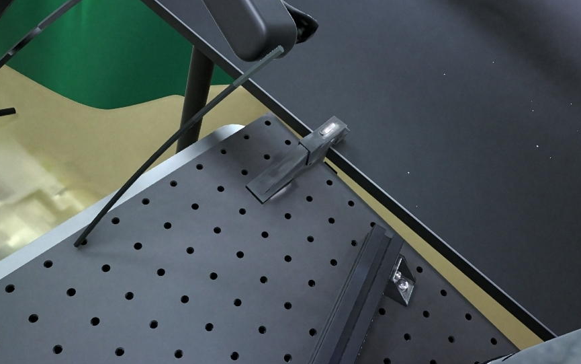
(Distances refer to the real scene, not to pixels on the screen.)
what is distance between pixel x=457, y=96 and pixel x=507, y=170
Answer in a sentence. That's roughly 11.1 centimeters.
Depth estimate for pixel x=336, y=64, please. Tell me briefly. 56.1 centimeters from the camera.
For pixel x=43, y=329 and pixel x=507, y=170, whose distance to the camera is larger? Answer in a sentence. I'd go with pixel x=507, y=170.
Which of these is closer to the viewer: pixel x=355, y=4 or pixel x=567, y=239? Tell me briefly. Pixel x=567, y=239.
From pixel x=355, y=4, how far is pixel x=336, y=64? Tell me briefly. Looks like 12.2 centimeters.
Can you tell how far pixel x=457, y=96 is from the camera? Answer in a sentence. I'd say 58.3 centimeters.
